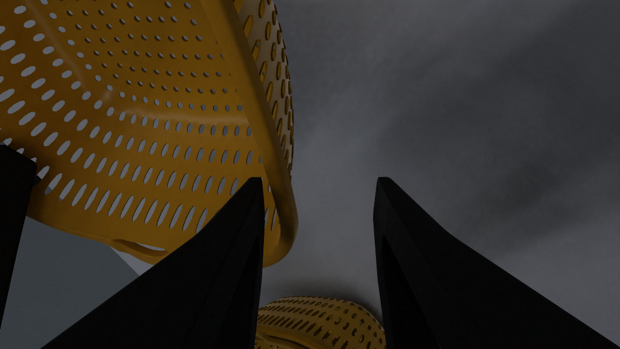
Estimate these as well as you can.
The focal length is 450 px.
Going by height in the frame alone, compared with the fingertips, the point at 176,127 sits higher.
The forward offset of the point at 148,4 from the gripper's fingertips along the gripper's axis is 6.9 cm.
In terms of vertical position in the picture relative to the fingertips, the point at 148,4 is further up.
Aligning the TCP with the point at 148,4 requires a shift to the left.
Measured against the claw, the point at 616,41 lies right.
